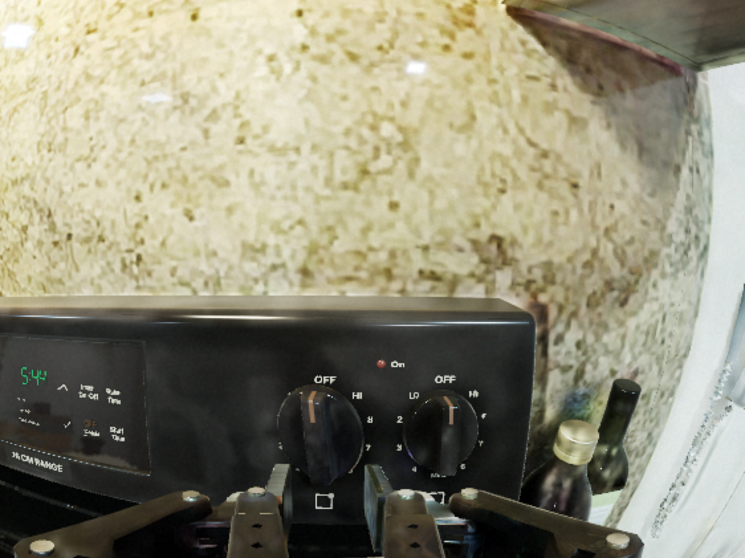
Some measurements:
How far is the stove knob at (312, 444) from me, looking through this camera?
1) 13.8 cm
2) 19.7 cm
2
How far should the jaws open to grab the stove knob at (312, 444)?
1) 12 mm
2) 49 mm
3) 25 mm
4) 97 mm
2
